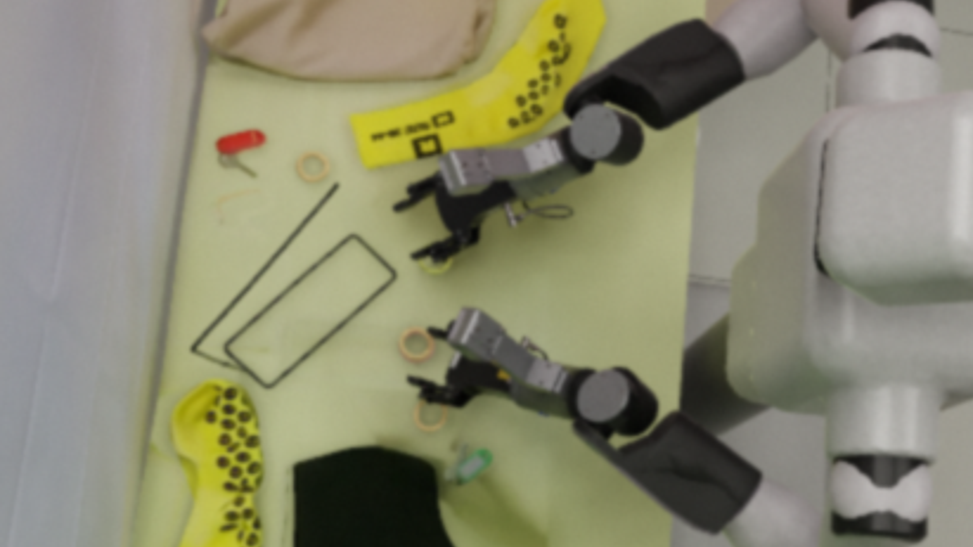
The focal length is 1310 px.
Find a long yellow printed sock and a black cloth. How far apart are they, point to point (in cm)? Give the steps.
Long yellow printed sock: at (531, 79), depth ≈ 165.1 cm
Black cloth: at (351, 515), depth ≈ 146.8 cm
Gap in the image plane ≈ 55.3 cm
Depth gap = 165.1 - 146.8 = 18.3 cm
Distance = √(gap in the image plane² + depth gap²) = √(55.3² + 18.3²) = 58.2 cm
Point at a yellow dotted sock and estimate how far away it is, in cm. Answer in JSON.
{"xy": [216, 472], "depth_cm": 145.8}
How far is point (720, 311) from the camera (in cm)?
216.5
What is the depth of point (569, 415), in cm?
140.9
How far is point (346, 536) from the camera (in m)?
1.459
